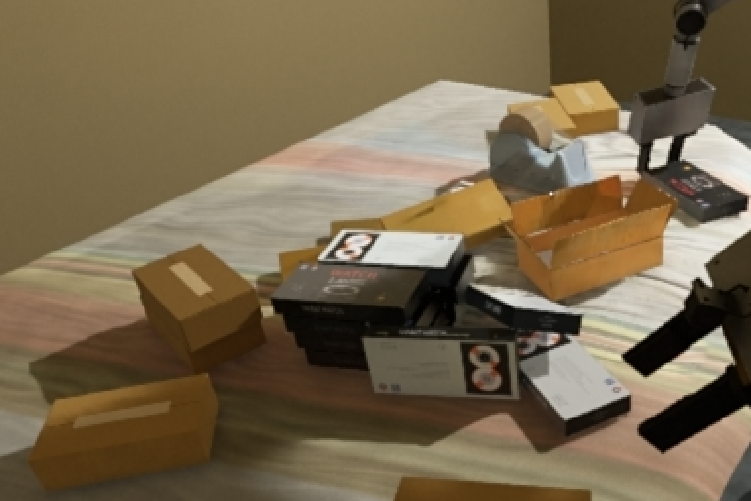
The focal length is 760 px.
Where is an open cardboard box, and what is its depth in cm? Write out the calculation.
Location: (630, 222)
Edges: (519, 256), (678, 205)
Size in the image = sqrt((678 - 519)**2 + (256 - 205)**2) = 167 px
Actual size ~ 26.0 cm
Distance = focal length * actual size / size in the image = 760 * 26.0 / 167 = 118.3 cm
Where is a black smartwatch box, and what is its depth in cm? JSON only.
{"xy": [685, 177], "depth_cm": 141.0}
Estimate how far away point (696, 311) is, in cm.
51.9
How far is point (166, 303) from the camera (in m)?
1.075
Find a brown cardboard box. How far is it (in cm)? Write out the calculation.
Location: (195, 276)
Edges: (155, 313), (240, 275)
Size in the image = sqrt((240 - 155)**2 + (313 - 275)**2) = 93 px
Actual size ~ 14.2 cm
Distance = focal length * actual size / size in the image = 760 * 14.2 / 93 = 116.0 cm
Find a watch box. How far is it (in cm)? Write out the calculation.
Location: (445, 360)
Edges: (367, 358), (520, 364)
Size in the image = sqrt((520 - 367)**2 + (364 - 358)**2) = 153 px
Actual size ~ 20.2 cm
Distance = focal length * actual size / size in the image = 760 * 20.2 / 153 = 100.3 cm
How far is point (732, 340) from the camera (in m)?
0.524
